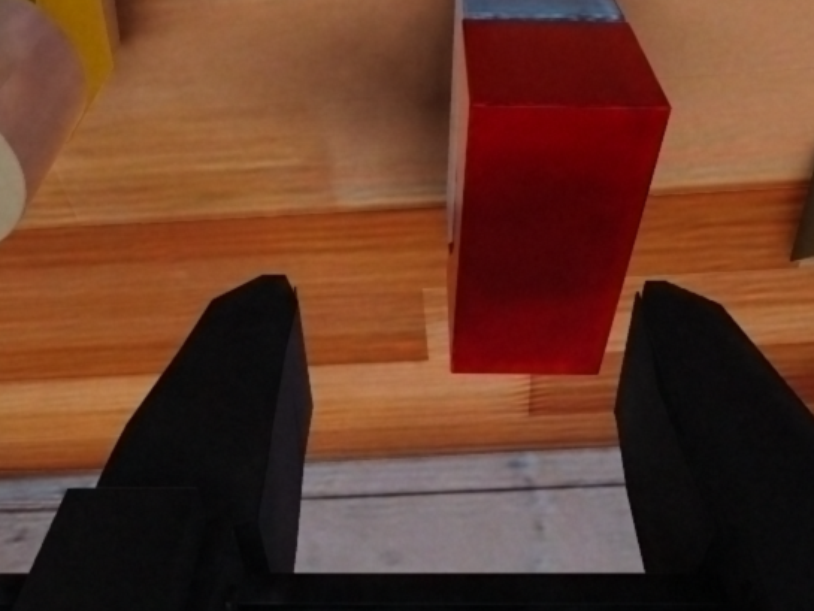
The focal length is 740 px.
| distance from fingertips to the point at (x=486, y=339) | 3.2 centimeters |
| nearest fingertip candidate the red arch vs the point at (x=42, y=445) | the red arch |
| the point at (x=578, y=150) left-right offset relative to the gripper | right: 1.7 centimeters |
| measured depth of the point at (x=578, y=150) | 11.1 centimeters |
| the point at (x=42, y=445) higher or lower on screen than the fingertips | lower |
